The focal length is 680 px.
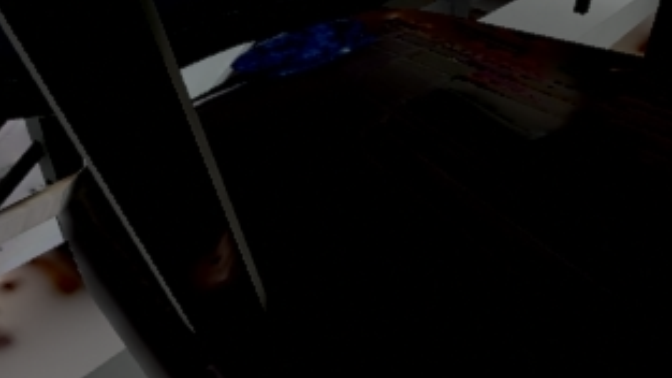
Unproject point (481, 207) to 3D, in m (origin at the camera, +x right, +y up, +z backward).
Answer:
(0.096, -0.012, -0.432)

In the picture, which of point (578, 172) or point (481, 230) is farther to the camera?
point (578, 172)

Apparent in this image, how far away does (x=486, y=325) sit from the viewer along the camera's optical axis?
35.7cm

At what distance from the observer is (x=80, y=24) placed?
20.3 cm

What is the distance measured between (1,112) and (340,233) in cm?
23.2

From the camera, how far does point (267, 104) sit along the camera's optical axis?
0.54 m

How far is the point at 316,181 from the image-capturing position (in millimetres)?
462

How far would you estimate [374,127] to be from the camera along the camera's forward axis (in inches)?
20.07

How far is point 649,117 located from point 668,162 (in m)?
0.06

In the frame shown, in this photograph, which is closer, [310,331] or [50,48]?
[50,48]

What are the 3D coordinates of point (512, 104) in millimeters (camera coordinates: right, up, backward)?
(142, 68, -528)

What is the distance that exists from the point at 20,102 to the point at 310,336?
0.25 meters

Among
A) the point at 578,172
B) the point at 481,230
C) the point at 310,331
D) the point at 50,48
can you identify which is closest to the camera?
the point at 50,48

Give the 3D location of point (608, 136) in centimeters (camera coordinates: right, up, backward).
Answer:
(20.5, 4.0, -48.8)

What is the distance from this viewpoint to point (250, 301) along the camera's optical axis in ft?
1.16

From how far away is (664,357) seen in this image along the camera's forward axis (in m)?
0.33

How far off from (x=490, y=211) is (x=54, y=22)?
296 millimetres

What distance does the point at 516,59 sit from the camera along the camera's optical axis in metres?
0.59

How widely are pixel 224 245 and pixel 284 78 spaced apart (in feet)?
0.95

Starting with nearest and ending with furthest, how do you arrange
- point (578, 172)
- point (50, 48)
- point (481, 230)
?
1. point (50, 48)
2. point (481, 230)
3. point (578, 172)

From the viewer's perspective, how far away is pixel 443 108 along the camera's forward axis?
1.729ft

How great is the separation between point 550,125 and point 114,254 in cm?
31.6
